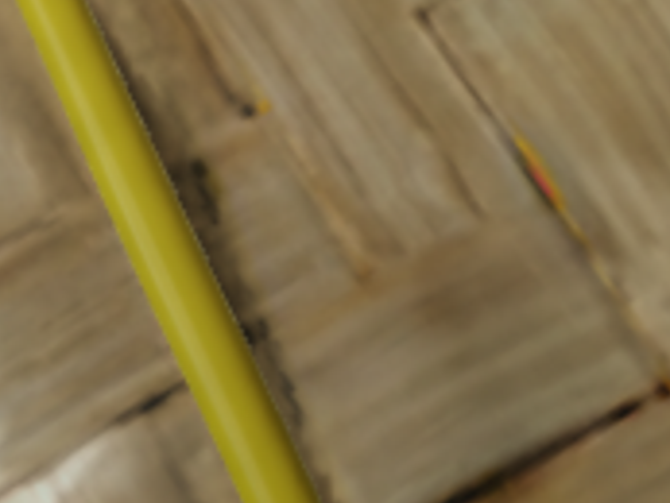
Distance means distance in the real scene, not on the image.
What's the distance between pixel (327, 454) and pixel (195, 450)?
0.3 inches
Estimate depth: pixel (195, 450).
5.3 inches
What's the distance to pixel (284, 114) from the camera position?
5.5 inches
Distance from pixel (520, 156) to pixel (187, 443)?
1.1 inches
